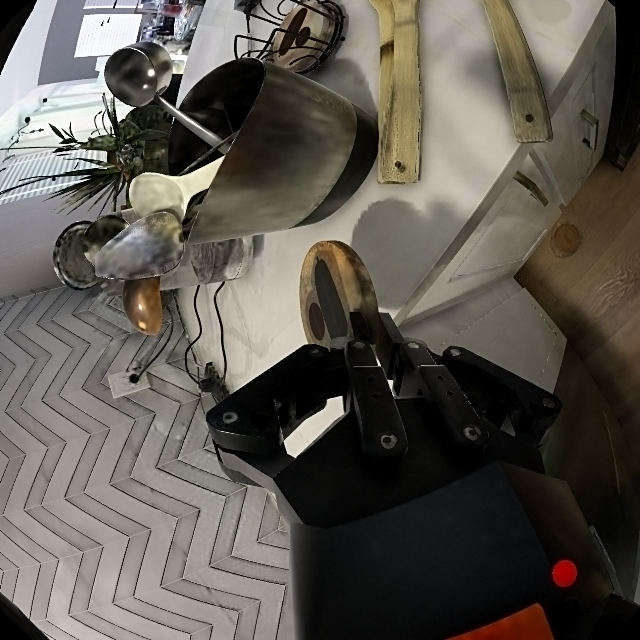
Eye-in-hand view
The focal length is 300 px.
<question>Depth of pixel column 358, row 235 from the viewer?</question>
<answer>293 mm</answer>
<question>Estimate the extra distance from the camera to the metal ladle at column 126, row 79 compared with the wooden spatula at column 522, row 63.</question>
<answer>59 mm</answer>
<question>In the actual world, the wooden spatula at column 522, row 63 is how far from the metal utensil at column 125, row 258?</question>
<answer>378 mm</answer>
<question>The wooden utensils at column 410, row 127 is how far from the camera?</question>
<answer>202 mm</answer>
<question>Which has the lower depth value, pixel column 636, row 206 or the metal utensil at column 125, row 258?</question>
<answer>the metal utensil at column 125, row 258</answer>
